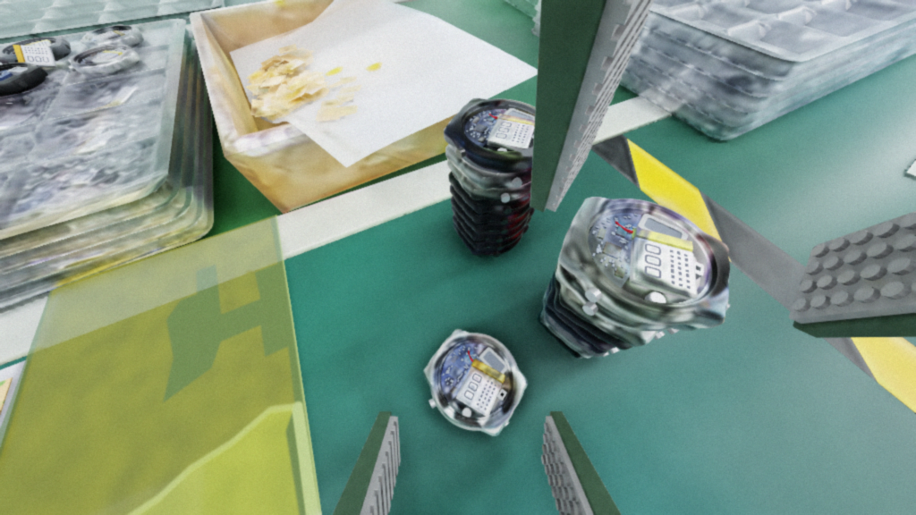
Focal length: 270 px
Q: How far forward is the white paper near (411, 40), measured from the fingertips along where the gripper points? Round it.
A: 0.19 meters
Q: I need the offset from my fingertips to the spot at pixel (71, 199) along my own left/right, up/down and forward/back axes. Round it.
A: 0.22 meters to the left, 0.09 meters up and 0.06 meters forward
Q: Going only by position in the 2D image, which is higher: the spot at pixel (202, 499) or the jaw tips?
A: the jaw tips
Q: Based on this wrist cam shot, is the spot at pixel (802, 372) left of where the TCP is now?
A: no
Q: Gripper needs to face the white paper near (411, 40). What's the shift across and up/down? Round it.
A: 0.05 meters to the left and 0.23 meters up
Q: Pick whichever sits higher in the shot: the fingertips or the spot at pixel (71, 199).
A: the spot at pixel (71, 199)
